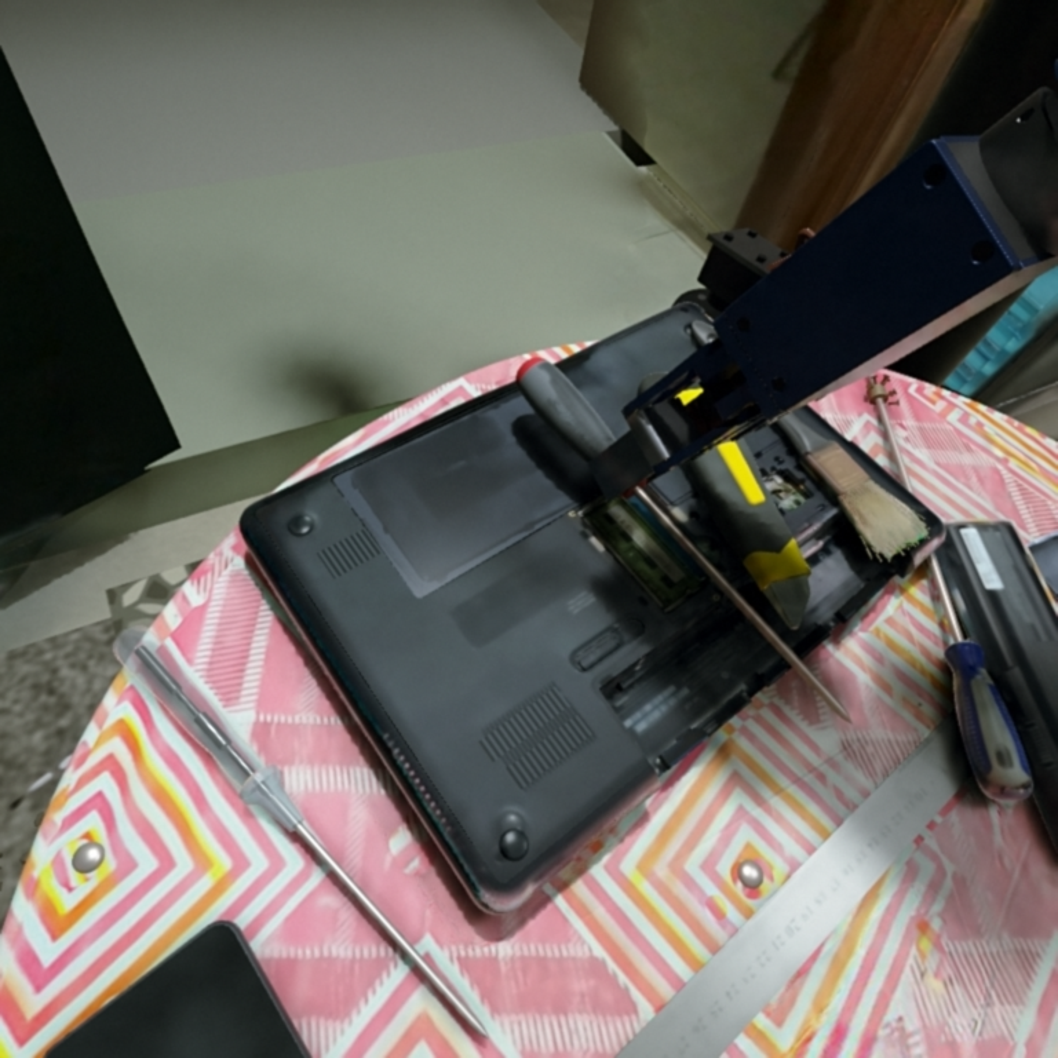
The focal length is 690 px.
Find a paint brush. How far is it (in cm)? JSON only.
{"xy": [834, 466], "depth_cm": 40.2}
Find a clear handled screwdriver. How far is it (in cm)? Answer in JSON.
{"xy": [188, 707], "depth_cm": 30.7}
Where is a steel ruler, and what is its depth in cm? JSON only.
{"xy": [853, 871], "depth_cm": 32.3}
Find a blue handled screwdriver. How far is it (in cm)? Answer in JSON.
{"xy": [996, 741], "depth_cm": 34.2}
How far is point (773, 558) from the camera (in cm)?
35.5
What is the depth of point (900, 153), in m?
1.162
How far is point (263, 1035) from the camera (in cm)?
25.6
